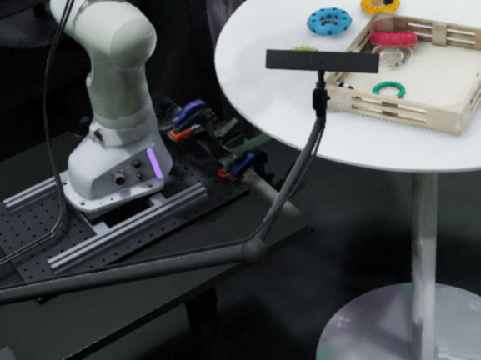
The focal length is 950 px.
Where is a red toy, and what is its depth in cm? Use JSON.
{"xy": [397, 41], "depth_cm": 192.7}
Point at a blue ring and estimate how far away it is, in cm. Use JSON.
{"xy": [341, 13], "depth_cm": 209.2}
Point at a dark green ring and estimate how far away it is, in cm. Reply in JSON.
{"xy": [399, 87], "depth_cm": 186.5}
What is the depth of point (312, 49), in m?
2.019
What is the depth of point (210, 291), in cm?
211.7
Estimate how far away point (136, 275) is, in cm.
137.7
